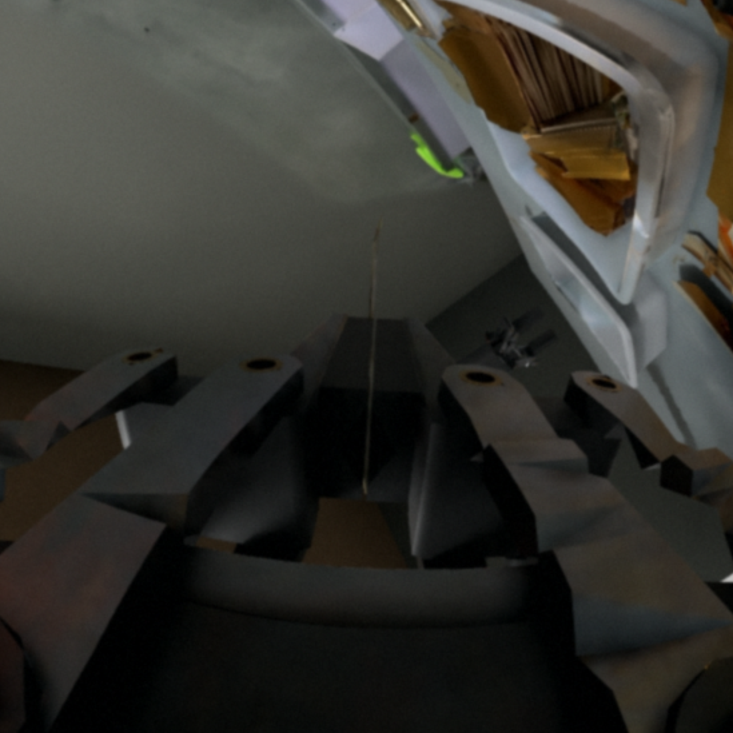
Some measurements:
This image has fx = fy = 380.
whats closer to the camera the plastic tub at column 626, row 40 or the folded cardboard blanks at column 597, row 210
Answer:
In the comparison between the plastic tub at column 626, row 40 and the folded cardboard blanks at column 597, row 210, the closer to the camera is the plastic tub.
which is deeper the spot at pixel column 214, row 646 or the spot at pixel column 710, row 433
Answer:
Measured from the camera, the farther of the spot at pixel column 214, row 646 and the spot at pixel column 710, row 433 is the spot at pixel column 710, row 433.
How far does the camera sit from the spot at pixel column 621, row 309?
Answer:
The spot at pixel column 621, row 309 sits 42.0 cm from the camera.
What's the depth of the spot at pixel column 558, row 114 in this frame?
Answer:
The spot at pixel column 558, row 114 sits 23.4 cm from the camera.
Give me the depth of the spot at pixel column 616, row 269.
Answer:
The spot at pixel column 616, row 269 lies at roughly 34.1 cm from the camera.
